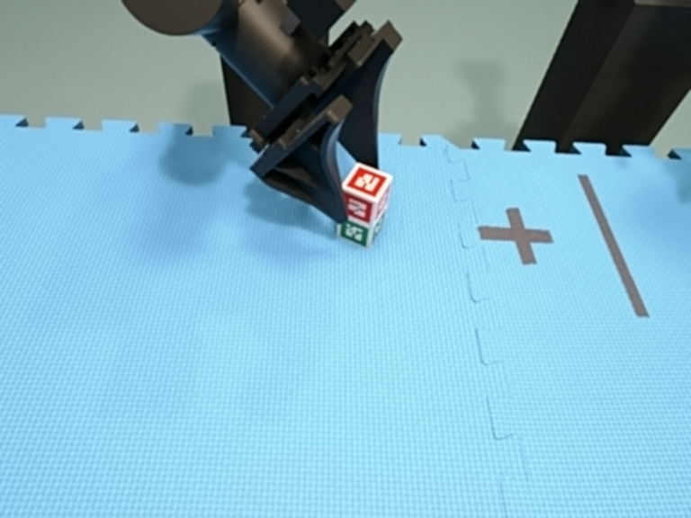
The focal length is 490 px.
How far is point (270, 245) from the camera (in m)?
0.441
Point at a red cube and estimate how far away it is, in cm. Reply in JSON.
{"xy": [367, 203], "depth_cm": 40.0}
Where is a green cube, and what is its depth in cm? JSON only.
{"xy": [358, 235], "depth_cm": 43.7}
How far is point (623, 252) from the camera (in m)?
0.464
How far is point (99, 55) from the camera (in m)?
1.439
